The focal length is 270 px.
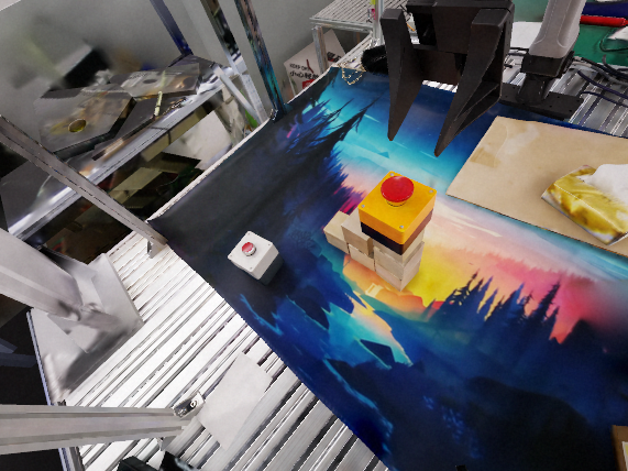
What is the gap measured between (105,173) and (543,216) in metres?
1.214

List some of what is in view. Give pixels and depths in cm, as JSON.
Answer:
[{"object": "orange button box", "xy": [406, 206], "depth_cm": 34.9}, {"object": "navy cloth", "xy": [617, 9], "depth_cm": 86.7}, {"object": "white paper", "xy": [227, 419], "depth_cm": 48.7}, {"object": "white button box", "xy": [256, 252], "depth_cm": 55.9}, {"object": "gold package", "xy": [573, 193], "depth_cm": 49.7}, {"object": "wooden block", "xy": [415, 255], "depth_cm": 45.1}]

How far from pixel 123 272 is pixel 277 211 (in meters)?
0.447

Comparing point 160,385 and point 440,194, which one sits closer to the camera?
point 160,385

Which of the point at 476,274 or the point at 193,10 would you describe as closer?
the point at 476,274

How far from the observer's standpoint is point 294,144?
83.8 centimetres

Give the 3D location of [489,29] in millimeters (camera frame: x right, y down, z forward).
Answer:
(129, -152, 200)

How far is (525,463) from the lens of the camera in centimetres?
38.0

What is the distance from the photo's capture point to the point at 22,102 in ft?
4.228

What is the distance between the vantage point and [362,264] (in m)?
0.582

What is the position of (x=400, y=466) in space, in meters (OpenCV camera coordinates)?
(0.125, 0.332, 0.403)

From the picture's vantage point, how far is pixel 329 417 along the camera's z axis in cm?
45.7

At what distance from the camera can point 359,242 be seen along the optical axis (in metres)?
0.506

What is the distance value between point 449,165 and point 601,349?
431 millimetres

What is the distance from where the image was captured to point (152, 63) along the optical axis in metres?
1.566

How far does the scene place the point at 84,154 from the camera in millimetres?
989

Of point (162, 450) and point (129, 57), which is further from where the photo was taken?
point (129, 57)

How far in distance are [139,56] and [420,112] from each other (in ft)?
5.327
